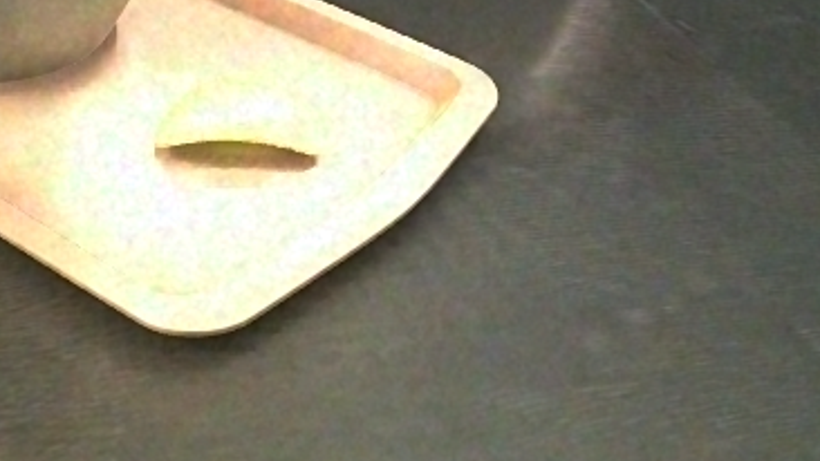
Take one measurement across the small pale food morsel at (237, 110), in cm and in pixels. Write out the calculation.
Actual span ≈ 4.3 cm
Opposite edges: (170, 107), (313, 115)
Span in the image = √((313 - 170)² + (115 - 107)²) = 143 px
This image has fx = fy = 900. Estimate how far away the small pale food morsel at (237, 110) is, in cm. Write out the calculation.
Depth = focal length · actual span / span in the image = 900 · 4.3 / 143 = 27.1 cm
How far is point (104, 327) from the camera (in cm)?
21.5
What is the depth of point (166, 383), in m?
0.20
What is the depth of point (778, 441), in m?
0.20
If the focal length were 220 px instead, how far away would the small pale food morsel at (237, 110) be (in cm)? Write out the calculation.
Depth = focal length · actual span / span in the image = 220 · 4.3 / 143 = 6.6 cm
